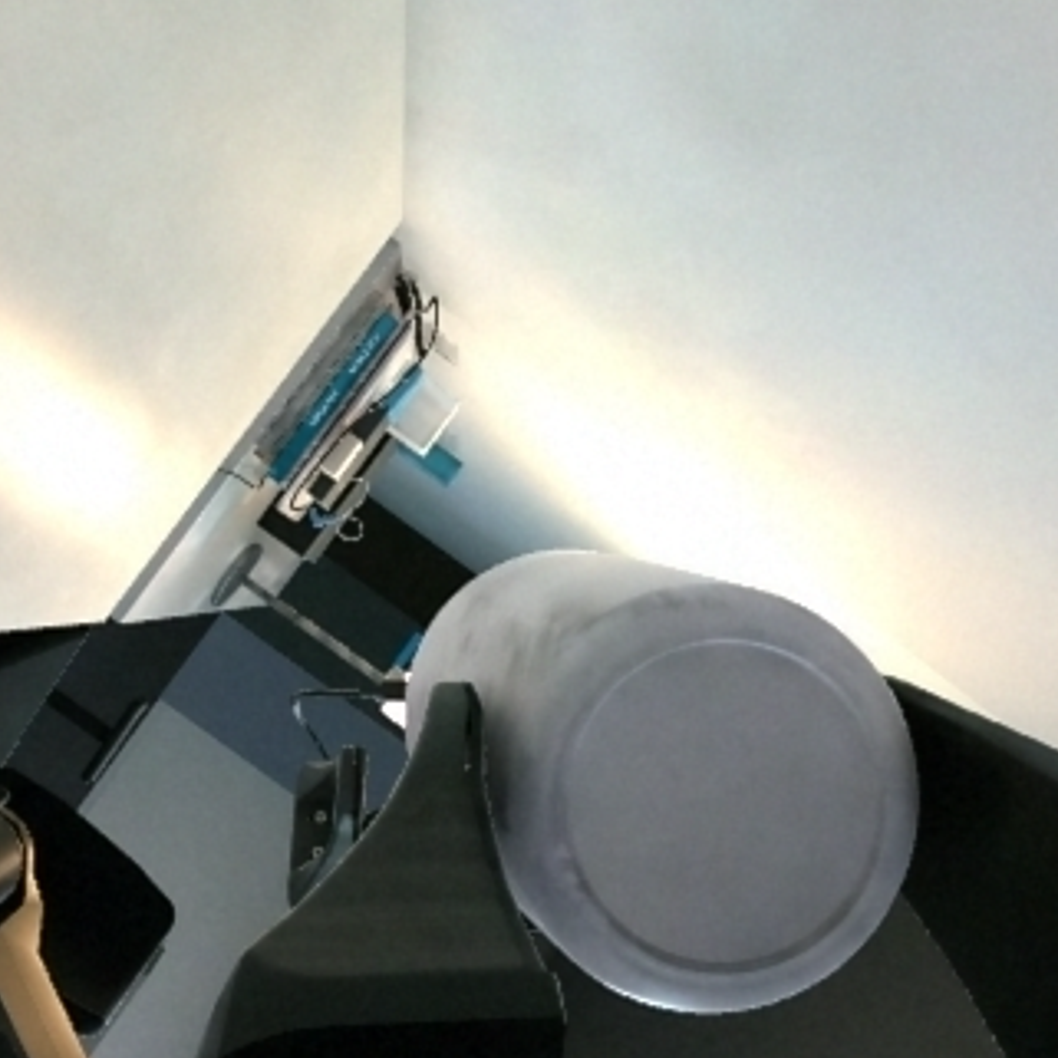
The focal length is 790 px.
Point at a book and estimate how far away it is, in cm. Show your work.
Pixel: (351, 377)
Opposite edges: (273, 478), (393, 316)
Size in pixels = √((393 - 273)² + (478 - 316)²) = 202 px
True size ≈ 26.6 cm
Distance = focal length · true size / size in pixels = 790 · 26.6 / 202 = 104.0 cm
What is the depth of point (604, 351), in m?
0.923
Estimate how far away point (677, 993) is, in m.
0.101
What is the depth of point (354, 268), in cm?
91.5
